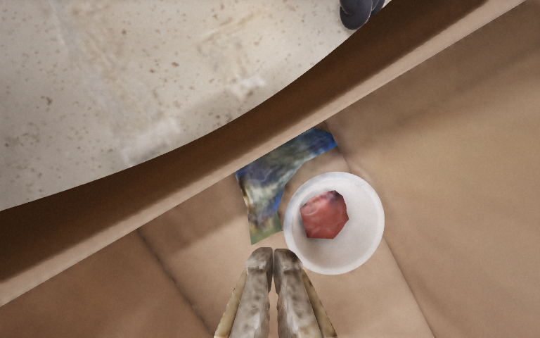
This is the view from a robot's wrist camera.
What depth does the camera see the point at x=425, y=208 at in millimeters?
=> 159 mm
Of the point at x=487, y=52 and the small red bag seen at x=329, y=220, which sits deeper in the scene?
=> the small red bag seen at x=329, y=220
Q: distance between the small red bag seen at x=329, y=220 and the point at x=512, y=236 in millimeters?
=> 154 mm
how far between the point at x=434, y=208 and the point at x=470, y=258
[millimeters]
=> 50 mm
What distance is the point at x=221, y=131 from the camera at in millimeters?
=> 18 mm
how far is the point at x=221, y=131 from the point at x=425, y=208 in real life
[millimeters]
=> 216 mm
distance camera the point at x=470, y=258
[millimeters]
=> 142 mm
